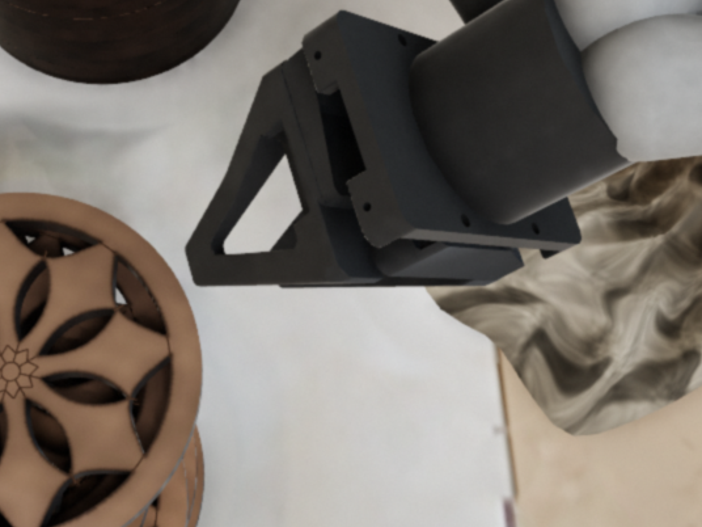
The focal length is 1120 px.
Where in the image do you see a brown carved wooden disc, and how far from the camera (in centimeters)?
(129, 363), 39.8 centimeters

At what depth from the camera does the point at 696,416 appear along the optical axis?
1.604ft

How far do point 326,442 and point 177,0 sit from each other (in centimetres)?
19.3

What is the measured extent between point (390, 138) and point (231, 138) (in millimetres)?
221

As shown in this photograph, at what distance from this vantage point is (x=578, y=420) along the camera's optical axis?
47.9 cm

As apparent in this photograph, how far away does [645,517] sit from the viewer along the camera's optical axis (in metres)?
0.474

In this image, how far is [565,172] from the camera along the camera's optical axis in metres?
0.303

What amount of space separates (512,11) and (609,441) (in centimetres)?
24.1

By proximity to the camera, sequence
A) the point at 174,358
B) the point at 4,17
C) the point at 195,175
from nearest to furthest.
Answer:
the point at 174,358, the point at 4,17, the point at 195,175

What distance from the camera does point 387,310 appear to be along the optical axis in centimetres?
49.0

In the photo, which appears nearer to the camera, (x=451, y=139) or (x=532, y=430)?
(x=451, y=139)

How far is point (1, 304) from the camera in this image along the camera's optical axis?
1.314 feet

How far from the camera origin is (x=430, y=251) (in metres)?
0.311

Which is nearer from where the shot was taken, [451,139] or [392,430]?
[451,139]

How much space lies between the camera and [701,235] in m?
0.490

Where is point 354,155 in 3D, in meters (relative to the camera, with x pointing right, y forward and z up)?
(0.001, 0.323, 0.031)

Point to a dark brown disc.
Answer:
(18, 45)

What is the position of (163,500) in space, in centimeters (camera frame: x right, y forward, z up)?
(-7.1, 42.2, -9.0)

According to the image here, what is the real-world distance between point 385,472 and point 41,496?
15.0 cm
